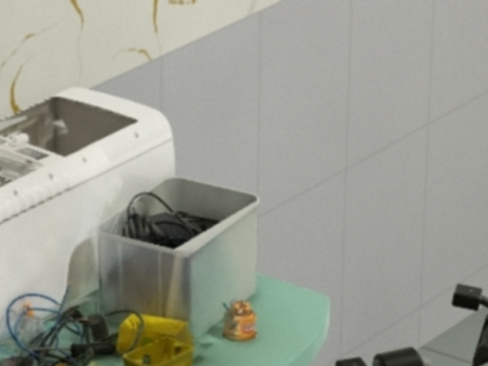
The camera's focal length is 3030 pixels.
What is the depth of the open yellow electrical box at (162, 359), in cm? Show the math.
Actual size ≈ 11.4 cm
Opposite edges: (123, 364), (192, 357)
Size in pixels = sqrt((192 - 123)^2 + (364 - 357)^2) = 69 px
Depth = focal length * actual size / size in pixels = 3030 * 11.4 / 69 = 500.6 cm
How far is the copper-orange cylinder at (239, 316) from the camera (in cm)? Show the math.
Actual size ≈ 6.8 cm
Opposite edges: (239, 301), (239, 341)
Size in pixels = 341 - 301 = 40 px
Depth = focal length * actual size / size in pixels = 3030 * 6.8 / 40 = 515.1 cm
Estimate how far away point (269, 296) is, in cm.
522.4
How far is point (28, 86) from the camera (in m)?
5.336
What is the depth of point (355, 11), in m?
6.197
